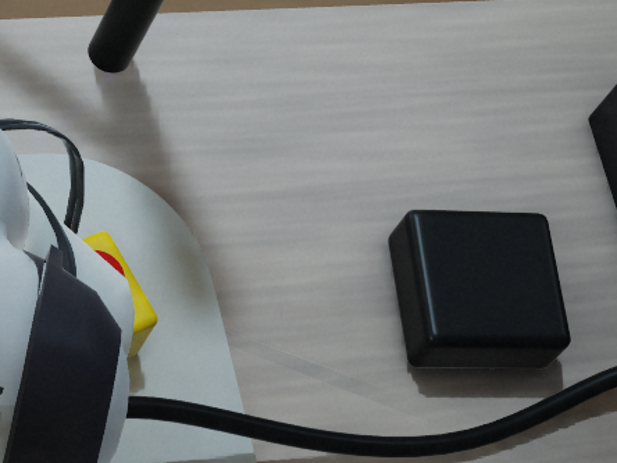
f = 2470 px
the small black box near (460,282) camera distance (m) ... 1.86
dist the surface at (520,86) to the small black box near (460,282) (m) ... 0.24
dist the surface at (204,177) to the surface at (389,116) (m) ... 0.17
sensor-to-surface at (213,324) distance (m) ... 1.83
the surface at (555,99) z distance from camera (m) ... 2.04
